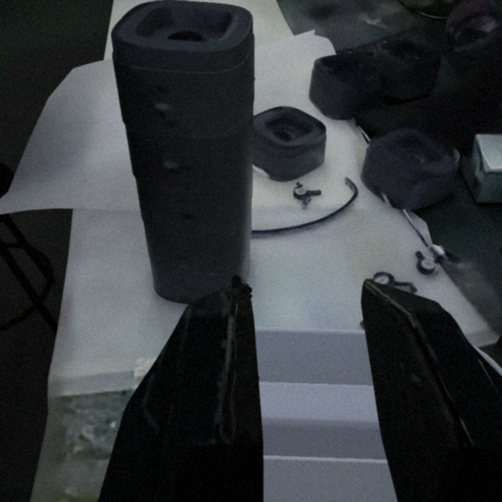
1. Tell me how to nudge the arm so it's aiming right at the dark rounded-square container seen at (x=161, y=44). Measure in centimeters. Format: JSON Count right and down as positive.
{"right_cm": -5.9, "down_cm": -3.2}
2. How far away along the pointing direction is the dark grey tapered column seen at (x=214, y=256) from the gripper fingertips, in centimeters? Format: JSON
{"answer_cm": 21.9}
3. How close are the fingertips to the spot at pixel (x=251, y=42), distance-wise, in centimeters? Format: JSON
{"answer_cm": 22.2}
